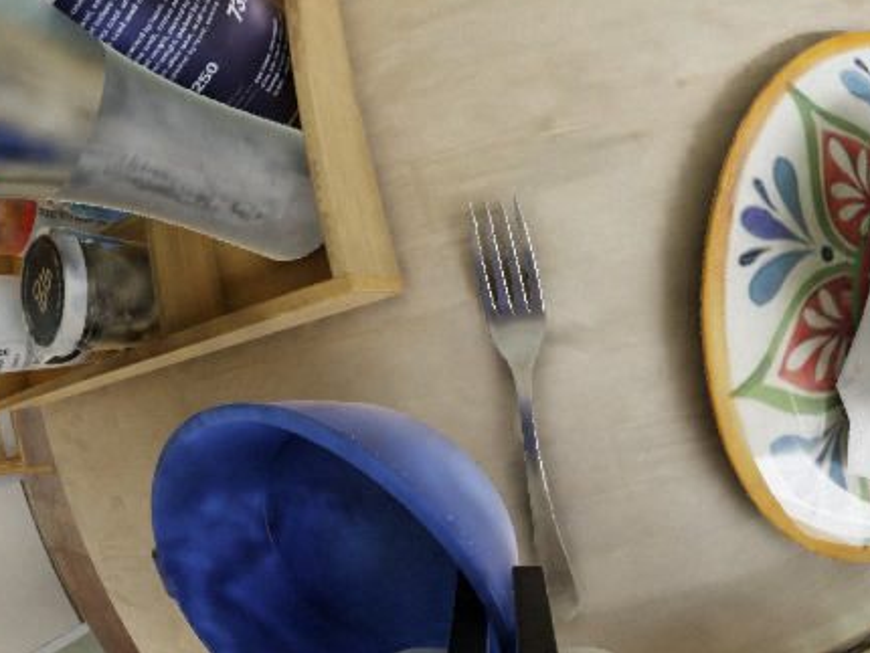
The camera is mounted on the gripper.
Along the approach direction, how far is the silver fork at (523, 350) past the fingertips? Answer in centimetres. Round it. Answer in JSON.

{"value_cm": 10}

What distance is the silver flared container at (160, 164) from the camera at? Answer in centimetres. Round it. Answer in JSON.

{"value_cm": 11}

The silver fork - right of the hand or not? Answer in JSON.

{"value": true}

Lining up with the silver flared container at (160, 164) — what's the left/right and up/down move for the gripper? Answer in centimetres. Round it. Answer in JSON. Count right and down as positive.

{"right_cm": -9, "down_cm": -11}

